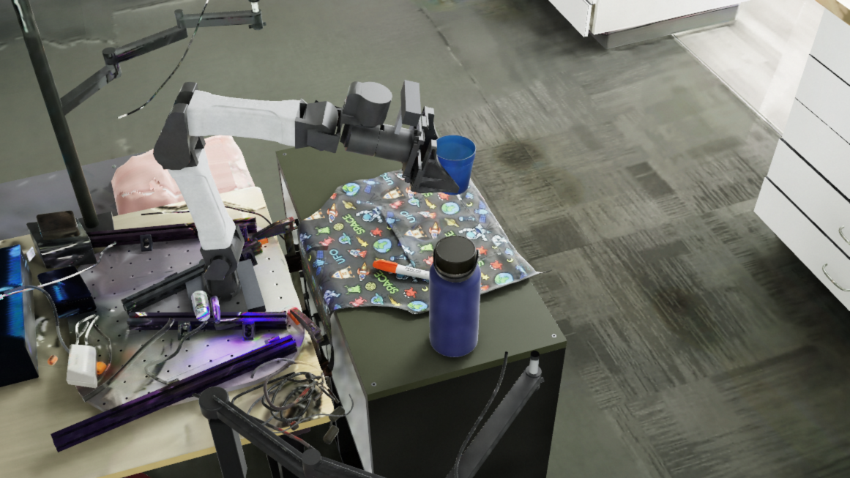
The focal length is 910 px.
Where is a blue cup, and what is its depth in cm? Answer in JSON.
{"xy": [459, 148], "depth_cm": 158.6}
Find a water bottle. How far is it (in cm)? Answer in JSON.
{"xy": [460, 331], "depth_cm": 162.7}
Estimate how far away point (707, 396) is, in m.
2.526
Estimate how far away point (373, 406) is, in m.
1.656
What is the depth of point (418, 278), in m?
1.828
